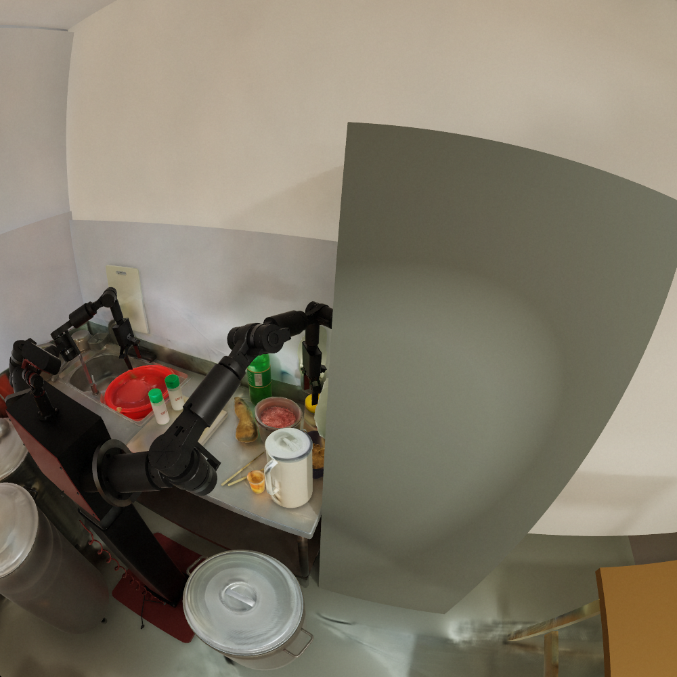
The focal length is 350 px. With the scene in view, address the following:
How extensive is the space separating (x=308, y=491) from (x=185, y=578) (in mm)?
928

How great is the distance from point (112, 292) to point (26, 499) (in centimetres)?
92.5

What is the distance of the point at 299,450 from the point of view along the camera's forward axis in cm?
97.5

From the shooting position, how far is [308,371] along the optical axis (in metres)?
1.182

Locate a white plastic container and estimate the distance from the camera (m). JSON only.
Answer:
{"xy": [287, 485], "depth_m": 0.995}

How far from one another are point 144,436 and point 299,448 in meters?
0.729

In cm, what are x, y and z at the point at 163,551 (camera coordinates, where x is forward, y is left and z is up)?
(110.0, 71.6, -87.2)

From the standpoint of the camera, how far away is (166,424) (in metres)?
1.307

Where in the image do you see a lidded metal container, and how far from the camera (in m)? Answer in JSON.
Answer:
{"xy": [294, 647], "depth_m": 0.862}

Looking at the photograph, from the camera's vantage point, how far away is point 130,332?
1.387m

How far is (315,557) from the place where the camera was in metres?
1.374

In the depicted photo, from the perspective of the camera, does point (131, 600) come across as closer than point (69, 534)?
Yes

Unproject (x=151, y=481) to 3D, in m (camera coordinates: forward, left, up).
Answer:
(0.644, 0.413, -0.318)

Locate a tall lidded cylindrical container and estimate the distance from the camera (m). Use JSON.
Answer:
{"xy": [56, 575], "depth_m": 0.773}

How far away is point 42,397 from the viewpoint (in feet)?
2.064

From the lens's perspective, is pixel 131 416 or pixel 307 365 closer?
pixel 307 365

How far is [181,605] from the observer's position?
1.166 metres

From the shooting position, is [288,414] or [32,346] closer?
[32,346]

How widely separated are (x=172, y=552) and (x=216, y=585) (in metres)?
0.776

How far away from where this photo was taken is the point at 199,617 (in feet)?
2.499
